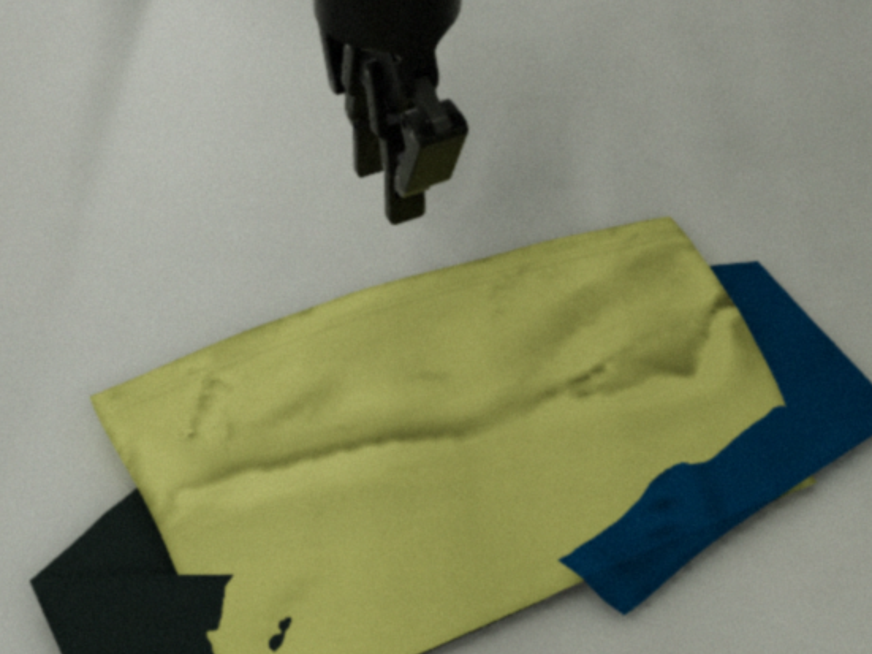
Judging from the image, the yellow cloth is about 47.5 cm long.
The yellow cloth sits 91.5 cm from the camera.
